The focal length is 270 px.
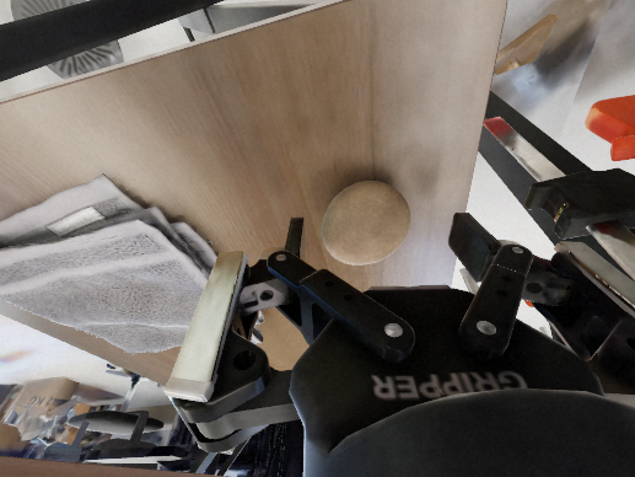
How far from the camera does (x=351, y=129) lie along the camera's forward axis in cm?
14.6

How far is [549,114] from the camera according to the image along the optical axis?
812mm

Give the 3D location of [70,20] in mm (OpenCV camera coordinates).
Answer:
(-218, -193, 261)

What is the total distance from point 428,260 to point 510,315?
15.1 centimetres

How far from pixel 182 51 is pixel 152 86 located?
2.4 cm

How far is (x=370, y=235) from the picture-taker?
0.482 ft

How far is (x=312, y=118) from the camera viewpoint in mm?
142

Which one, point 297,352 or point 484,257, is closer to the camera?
point 484,257

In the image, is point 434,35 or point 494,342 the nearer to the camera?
point 494,342

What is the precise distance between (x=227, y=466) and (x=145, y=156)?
643mm

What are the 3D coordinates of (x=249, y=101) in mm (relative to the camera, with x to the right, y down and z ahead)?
(-32, -67, 137)

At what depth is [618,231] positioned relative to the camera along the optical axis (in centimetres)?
15.9

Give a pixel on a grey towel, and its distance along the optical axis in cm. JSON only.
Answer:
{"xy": [65, 256], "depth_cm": 19.3}

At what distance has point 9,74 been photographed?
0.242 meters

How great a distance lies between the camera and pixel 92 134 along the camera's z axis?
152mm

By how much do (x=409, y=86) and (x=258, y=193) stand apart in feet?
0.339

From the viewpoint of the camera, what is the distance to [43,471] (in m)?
0.255

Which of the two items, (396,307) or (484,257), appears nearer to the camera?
(396,307)
